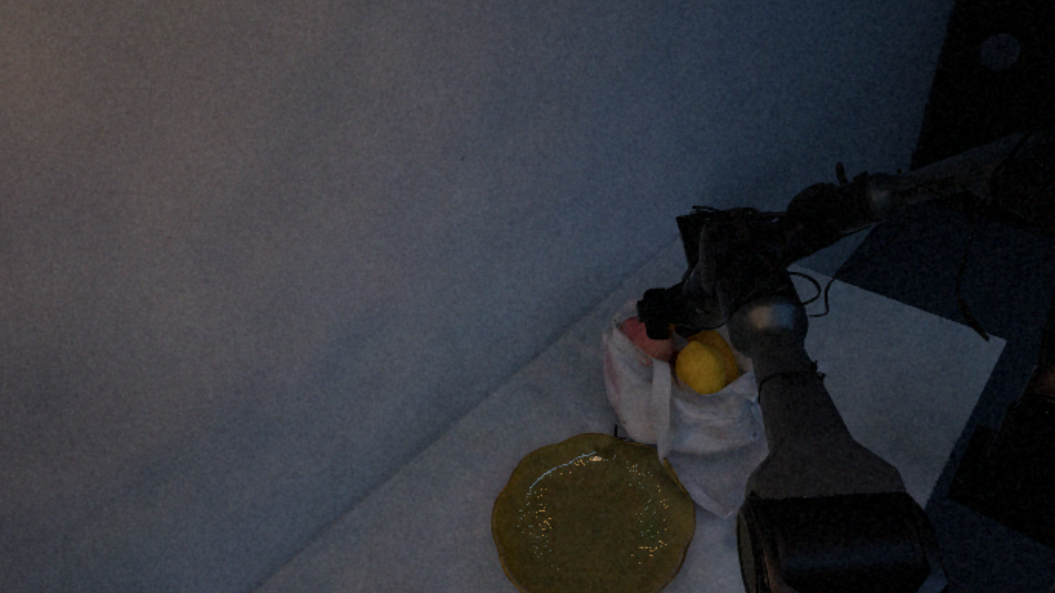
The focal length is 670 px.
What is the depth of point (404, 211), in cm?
78.6
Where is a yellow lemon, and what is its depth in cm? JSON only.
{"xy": [697, 357], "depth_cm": 86.7}
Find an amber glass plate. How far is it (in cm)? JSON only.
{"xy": [587, 556], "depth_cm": 81.3}
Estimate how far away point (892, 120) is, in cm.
228.8
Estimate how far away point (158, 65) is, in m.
0.537
